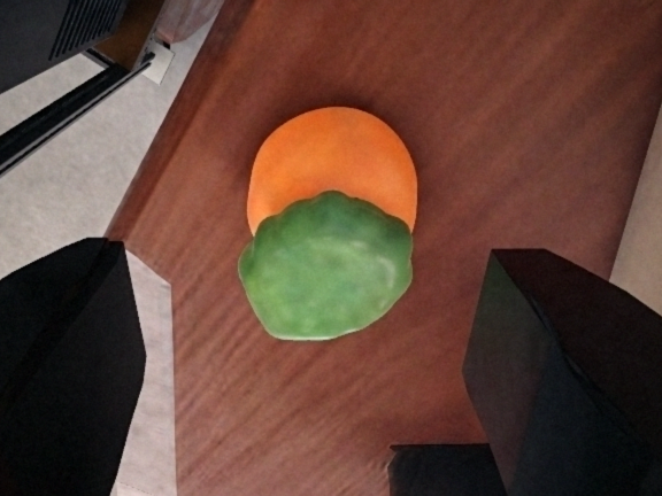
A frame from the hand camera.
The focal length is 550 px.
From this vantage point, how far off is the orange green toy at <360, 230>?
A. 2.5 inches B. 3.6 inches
B.
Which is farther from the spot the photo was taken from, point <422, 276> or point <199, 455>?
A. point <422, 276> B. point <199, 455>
B.
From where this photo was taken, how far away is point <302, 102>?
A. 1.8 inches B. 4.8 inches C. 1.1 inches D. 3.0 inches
B.
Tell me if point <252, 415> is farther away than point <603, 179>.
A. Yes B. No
A.
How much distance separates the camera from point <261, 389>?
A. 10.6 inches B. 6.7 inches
B.
